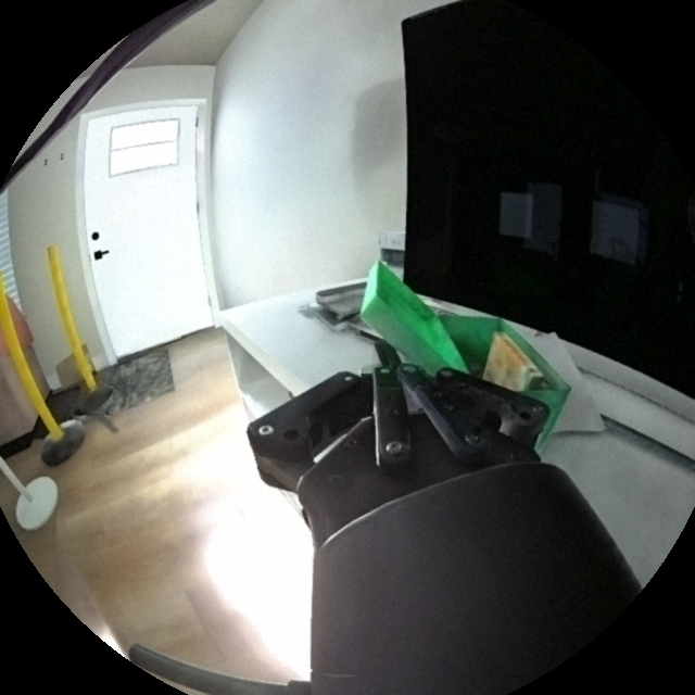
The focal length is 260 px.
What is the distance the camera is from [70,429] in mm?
803

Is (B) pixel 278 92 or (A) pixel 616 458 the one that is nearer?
(A) pixel 616 458

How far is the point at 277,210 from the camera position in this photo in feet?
3.513

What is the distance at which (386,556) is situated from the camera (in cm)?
3.2

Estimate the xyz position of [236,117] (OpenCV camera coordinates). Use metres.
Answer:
(-0.705, -1.456, 1.110)

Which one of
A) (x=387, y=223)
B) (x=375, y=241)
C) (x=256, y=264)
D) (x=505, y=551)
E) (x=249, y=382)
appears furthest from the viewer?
(x=256, y=264)

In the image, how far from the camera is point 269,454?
8.2 cm

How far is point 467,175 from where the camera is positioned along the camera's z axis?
0.293 m

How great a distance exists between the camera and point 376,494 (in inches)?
2.49

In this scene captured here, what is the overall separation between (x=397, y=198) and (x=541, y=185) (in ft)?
1.517

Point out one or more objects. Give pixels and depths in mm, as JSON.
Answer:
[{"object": "yellow post", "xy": [96, 404], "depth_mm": 1023}]

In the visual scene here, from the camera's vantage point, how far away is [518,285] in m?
0.294

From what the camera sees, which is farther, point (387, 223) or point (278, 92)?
point (278, 92)

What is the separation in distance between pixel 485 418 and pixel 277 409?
0.322ft

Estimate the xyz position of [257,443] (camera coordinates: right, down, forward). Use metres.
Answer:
(-0.030, 0.032, 0.081)

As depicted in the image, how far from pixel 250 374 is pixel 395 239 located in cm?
46.0

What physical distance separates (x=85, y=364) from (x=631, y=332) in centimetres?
226.5

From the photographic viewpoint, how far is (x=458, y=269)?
1.177 feet
